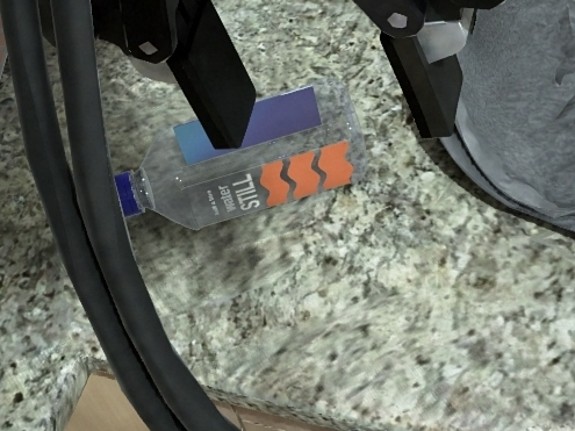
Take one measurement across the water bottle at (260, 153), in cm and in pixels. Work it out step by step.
Actual span ≈ 16.3 cm
Edges: (133, 192), (359, 123)
Span in pixels = √((359 − 133)² + (192 − 123)²) = 236 px
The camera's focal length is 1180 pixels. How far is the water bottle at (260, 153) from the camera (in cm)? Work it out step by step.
Depth = focal length × actual span / span in pixels = 1180 × 16.3 / 236 = 81.5 cm
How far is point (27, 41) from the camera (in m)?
0.117
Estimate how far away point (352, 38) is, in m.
0.919
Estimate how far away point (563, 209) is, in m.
0.752
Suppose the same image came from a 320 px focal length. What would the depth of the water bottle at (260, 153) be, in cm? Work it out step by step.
Depth = focal length × actual span / span in pixels = 320 × 16.3 / 236 = 22.1 cm
